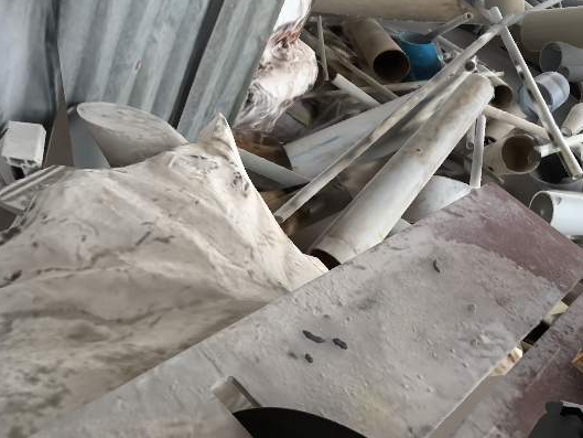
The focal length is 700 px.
Question: What is the real-world size of the pvc pipe offcut at 525,159 at its longest?
Answer: About 0.5 ft, I think.

Question: Depth estimate for the long thin plastic offcut at 343,162, please.
Answer: Around 4.8 ft.

